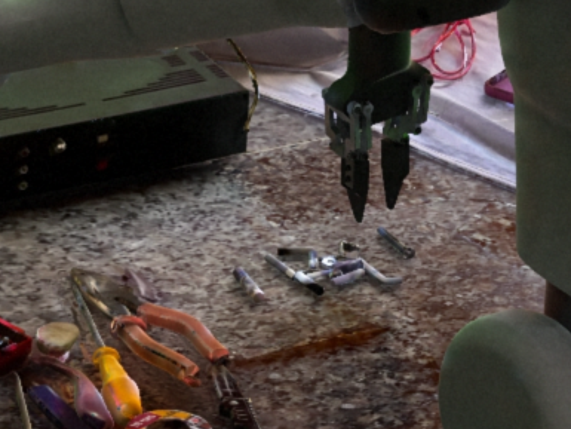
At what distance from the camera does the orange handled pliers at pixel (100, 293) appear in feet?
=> roughly 9.3 ft
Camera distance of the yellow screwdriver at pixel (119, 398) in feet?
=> roughly 8.8 ft
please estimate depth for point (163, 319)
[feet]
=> roughly 9.1 ft
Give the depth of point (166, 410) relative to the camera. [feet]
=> roughly 8.7 ft
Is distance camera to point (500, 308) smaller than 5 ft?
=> no
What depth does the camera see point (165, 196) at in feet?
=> roughly 9.9 ft
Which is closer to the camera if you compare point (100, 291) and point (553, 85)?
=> point (553, 85)
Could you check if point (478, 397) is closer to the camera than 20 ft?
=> yes
